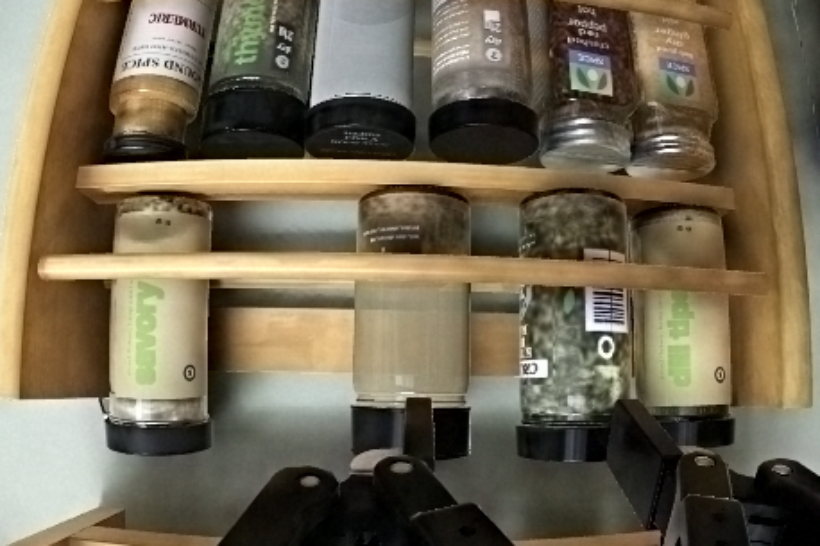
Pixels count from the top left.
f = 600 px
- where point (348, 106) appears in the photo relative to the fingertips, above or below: above
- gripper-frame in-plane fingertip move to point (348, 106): left 56 millimeters, up 95 millimeters
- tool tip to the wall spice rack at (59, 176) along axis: 67 millimeters
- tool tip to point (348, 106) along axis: 93 millimeters
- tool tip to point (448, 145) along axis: 108 millimeters
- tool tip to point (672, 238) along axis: 82 millimeters
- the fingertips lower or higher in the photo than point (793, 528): higher
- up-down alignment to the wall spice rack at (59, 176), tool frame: up 76 millimeters
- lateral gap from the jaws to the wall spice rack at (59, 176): left 175 millimeters
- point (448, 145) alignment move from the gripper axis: left 15 millimeters, up 79 millimeters
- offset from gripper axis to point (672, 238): right 79 millimeters, up 43 millimeters
